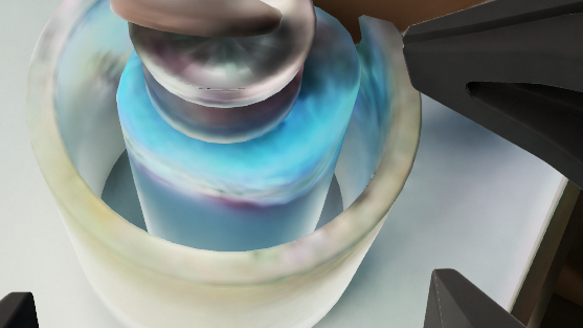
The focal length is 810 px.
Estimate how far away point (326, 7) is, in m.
0.204
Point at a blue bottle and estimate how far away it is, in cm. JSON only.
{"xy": [262, 79], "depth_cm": 15.7}
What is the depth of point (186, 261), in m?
0.169
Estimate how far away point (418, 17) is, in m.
0.199
